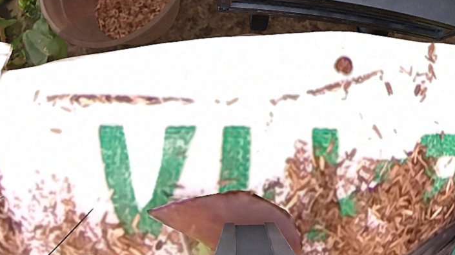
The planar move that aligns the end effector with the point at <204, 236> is 21 millimetres left and 2 millimetres up.
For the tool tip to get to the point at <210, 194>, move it 18 millimetres left, 23 millimetres up and 8 millimetres forward.
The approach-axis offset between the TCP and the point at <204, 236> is 8 millimetres.
